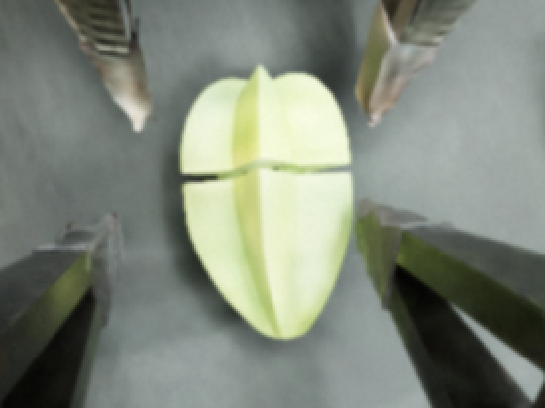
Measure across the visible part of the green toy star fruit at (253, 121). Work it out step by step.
Physical span ≈ 4.6 cm
Endpoints: (184, 127), (340, 115)
Span in the image = √((340 − 184)² + (127 − 115)²) = 156 px
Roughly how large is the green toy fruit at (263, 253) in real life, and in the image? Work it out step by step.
Physical span ≈ 4.3 cm
Endpoints: (198, 253), (344, 253)
Span in the image = 344 − 198 = 146 px
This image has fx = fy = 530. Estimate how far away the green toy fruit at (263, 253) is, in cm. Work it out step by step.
Depth = focal length × physical span / span in the image = 530 × 4.3 / 146 = 15.6 cm
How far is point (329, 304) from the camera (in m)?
0.178
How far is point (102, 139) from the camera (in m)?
0.181
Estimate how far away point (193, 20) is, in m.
0.185
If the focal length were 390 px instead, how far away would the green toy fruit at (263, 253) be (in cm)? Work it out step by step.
Depth = focal length × physical span / span in the image = 390 × 4.3 / 146 = 11.5 cm
